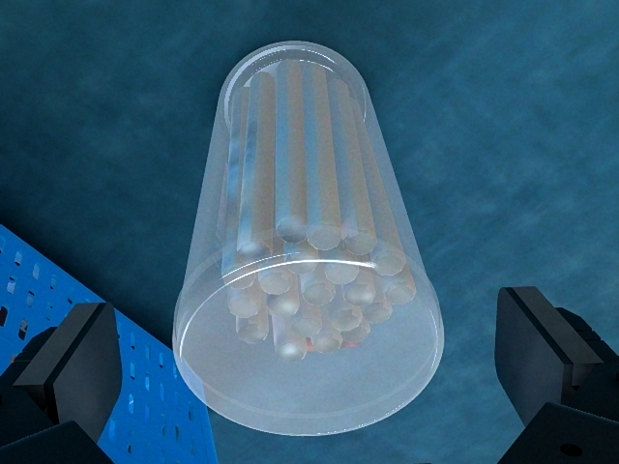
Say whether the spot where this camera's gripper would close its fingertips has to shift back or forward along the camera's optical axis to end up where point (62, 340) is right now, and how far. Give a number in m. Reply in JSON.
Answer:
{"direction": "back", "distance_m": 0.029}

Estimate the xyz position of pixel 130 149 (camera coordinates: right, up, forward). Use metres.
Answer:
(-0.062, 0.029, 0.235)

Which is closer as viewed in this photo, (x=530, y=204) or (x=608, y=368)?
(x=608, y=368)

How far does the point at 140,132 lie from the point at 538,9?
0.441 feet

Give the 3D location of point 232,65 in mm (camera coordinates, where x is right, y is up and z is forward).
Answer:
(-25, 53, 218)

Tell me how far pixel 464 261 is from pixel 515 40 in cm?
9.1

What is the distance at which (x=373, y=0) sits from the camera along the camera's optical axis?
206 mm

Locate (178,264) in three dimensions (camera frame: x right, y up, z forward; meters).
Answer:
(-0.052, -0.013, 0.268)

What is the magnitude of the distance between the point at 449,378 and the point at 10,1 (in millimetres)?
234

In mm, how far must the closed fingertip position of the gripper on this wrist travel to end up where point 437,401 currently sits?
190

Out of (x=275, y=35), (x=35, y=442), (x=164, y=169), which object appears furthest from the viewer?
(x=164, y=169)

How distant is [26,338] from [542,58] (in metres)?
0.185

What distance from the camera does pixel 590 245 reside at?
0.875 ft

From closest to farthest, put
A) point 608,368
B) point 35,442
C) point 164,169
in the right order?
1. point 35,442
2. point 608,368
3. point 164,169

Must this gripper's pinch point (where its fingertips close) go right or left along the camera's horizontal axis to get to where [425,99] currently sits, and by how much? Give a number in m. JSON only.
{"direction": "right", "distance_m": 0.039}

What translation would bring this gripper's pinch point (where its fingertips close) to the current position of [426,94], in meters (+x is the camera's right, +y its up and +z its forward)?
(0.039, 0.067, 0.071)

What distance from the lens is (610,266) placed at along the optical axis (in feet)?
0.898

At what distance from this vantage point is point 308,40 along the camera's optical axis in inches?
8.39

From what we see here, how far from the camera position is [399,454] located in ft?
1.146

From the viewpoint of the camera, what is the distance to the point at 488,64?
219 millimetres

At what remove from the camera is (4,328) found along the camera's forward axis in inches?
8.06

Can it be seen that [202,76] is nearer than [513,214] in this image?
Yes

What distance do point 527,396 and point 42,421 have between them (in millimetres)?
87

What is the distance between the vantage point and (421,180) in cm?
24.6

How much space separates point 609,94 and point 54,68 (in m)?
0.182

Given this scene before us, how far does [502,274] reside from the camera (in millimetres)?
275

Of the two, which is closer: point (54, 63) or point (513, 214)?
point (54, 63)
